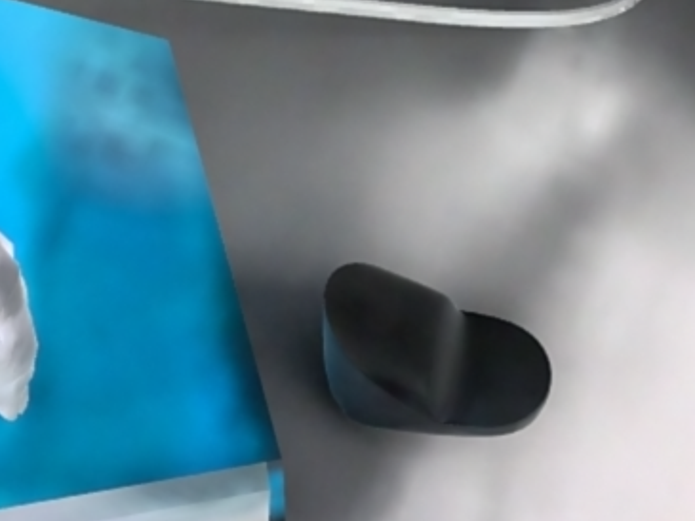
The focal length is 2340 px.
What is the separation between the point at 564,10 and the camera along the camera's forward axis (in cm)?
66.1

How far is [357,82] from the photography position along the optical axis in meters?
0.64

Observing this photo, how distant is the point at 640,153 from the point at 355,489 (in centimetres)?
13.1

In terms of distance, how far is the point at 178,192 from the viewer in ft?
1.79

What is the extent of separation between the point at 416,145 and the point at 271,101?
0.04 m

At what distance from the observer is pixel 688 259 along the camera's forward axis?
2.079 feet

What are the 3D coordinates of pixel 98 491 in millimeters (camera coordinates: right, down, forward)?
(-55, 51, 518)

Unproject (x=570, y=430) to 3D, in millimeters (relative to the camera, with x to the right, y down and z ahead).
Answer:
(57, 44, 605)

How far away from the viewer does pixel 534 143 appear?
0.64 m

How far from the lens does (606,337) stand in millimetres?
619

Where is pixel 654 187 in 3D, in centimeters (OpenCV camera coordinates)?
(8.4, -2.0, 64.1)

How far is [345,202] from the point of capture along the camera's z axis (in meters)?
0.62

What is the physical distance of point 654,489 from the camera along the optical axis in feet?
1.98

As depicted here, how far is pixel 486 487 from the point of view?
59.4 cm

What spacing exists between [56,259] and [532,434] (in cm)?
14.0
